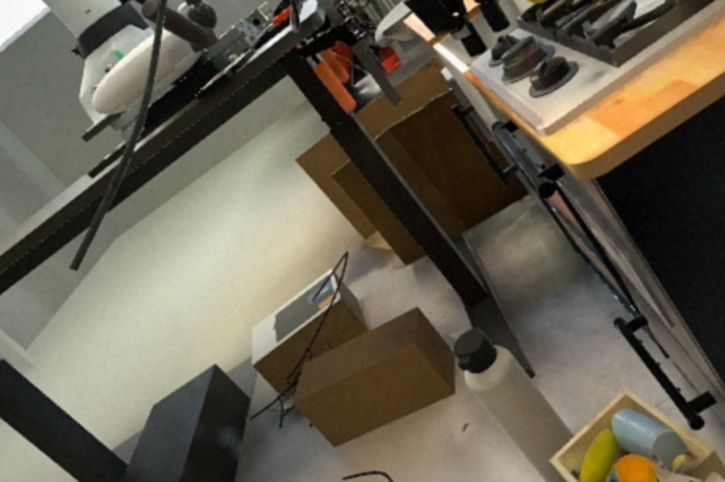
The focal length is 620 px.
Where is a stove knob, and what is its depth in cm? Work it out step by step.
Location: (549, 68)
Endpoints: (531, 81), (568, 63)
Size in the image = √((568 − 531)² + (81 − 63)²) = 41 px
Real size ≈ 3.5 cm
Depth = focal length × real size ÷ size in the image = 620 × 3.5 ÷ 41 = 52.9 cm
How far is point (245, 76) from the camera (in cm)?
89.6
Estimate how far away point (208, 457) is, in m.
1.398
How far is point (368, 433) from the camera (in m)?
1.274
